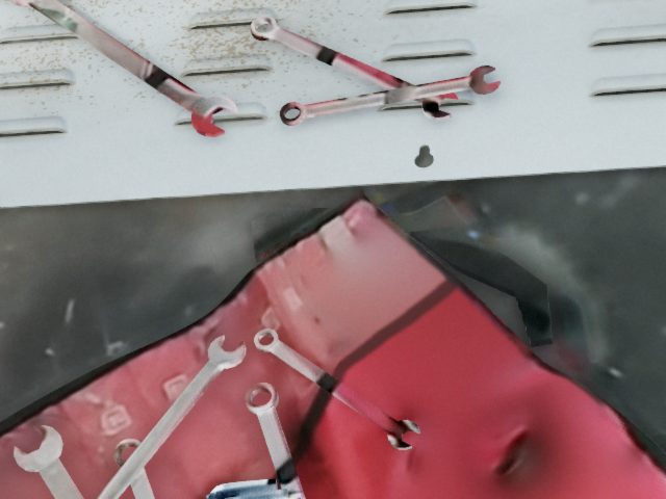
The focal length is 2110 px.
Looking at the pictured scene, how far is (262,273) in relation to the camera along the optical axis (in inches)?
49.08

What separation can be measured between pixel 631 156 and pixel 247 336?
251mm

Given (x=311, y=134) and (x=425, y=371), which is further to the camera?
(x=311, y=134)

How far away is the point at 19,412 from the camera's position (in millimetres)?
1219

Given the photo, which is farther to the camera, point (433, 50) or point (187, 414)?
point (433, 50)

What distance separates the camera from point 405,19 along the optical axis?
134.6cm

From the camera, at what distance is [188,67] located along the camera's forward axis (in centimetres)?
135.1

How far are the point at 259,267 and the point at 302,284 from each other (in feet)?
0.099

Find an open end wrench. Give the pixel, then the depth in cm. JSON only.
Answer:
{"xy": [62, 489], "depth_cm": 117.7}

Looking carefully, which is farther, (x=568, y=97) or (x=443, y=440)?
(x=568, y=97)

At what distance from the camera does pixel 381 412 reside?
1.172 metres

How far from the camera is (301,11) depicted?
1366 millimetres

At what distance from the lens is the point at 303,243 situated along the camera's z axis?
1.254m

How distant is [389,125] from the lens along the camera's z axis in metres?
1.297

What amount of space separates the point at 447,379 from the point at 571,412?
7.3 cm

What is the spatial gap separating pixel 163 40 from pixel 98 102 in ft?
0.205

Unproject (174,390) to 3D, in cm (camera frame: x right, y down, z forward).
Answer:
(-9.1, 8.1, 120.9)

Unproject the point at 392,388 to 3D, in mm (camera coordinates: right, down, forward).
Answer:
(34, 78, 1183)
